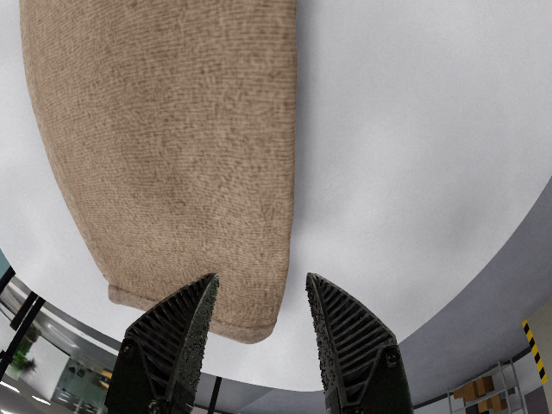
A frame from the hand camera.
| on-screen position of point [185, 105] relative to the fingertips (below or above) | Above |
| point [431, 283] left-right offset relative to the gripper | Right: 0.118 m |
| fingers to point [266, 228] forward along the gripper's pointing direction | 0.009 m |
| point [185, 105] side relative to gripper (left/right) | Left |
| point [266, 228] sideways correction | Right: 0.002 m |
